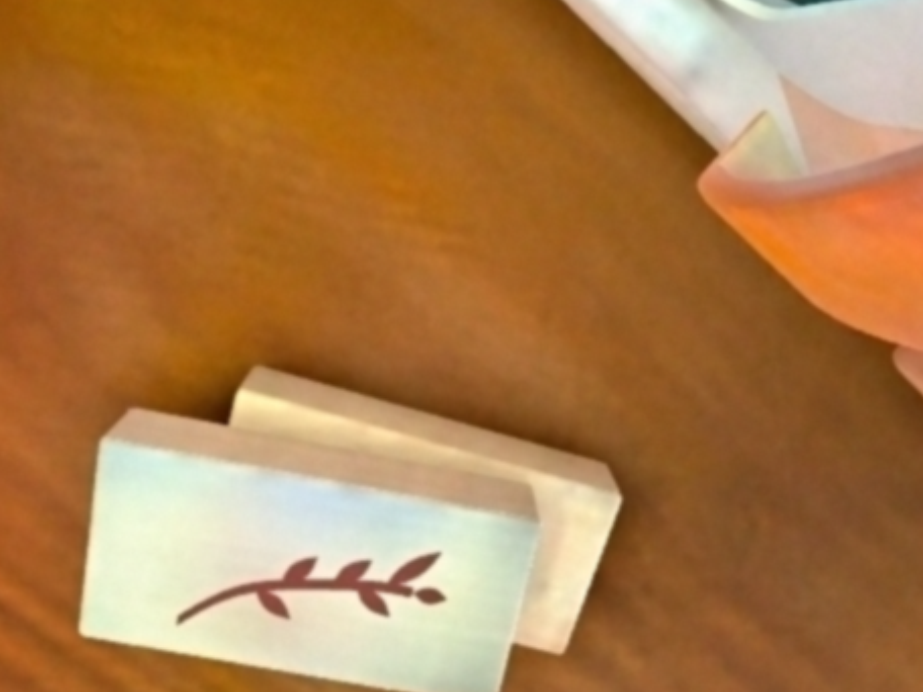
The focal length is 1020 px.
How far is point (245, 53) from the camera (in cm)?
14.9
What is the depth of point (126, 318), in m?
0.161
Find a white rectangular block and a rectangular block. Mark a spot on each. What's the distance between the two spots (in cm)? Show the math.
White rectangular block: pixel (169, 502), depth ≈ 14.0 cm
Rectangular block: pixel (581, 482), depth ≈ 15.6 cm
Gap in the image plane ≈ 5.9 cm
Depth gap = 15.6 - 14.0 = 1.6 cm
Straight-line distance = √(gap in the image plane² + depth gap²) = √(5.9² + 1.6²) = 6.1 cm
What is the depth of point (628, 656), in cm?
18.2
